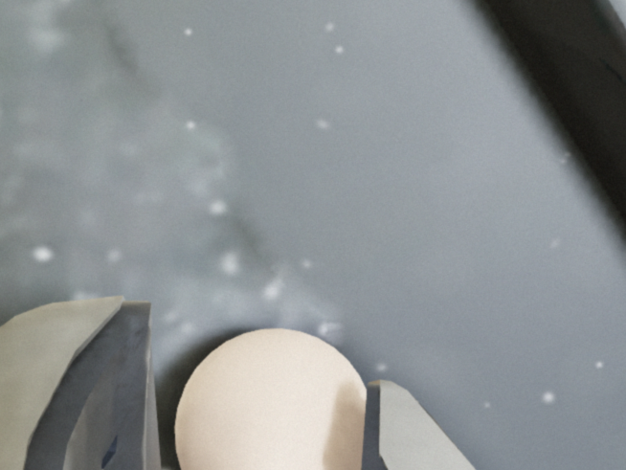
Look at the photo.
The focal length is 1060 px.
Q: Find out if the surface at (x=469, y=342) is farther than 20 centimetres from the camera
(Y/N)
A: N
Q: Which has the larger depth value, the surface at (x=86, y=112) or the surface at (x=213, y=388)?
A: the surface at (x=86, y=112)
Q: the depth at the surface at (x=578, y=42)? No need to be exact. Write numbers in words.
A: thirteen centimetres
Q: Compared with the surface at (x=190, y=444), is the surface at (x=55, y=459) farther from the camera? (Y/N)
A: N
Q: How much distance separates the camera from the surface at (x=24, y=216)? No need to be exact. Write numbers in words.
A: fourteen centimetres
